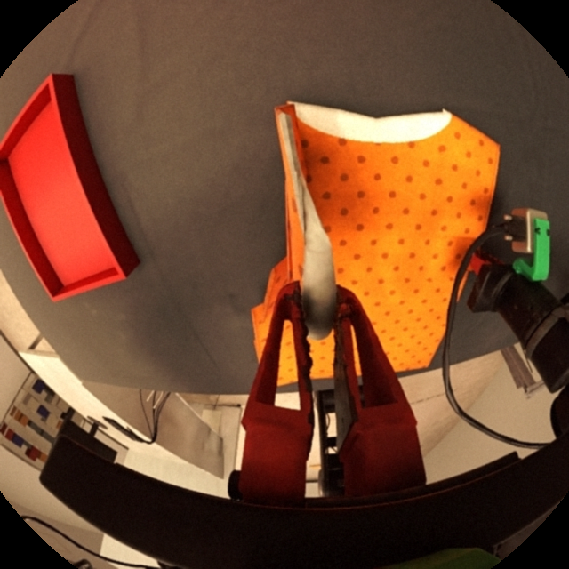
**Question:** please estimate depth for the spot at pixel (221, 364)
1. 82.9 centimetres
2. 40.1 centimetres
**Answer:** 2. 40.1 centimetres

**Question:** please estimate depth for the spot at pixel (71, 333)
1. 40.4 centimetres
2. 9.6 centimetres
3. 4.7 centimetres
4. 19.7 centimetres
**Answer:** 1. 40.4 centimetres

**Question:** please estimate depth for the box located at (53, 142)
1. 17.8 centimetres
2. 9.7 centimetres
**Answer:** 1. 17.8 centimetres

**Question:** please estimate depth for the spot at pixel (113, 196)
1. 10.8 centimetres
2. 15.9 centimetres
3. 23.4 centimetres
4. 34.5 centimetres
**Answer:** 3. 23.4 centimetres

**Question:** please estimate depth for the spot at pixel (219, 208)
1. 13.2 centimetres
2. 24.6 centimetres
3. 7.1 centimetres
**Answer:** 2. 24.6 centimetres

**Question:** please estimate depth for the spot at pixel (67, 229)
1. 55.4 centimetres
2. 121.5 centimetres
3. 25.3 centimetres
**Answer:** 3. 25.3 centimetres

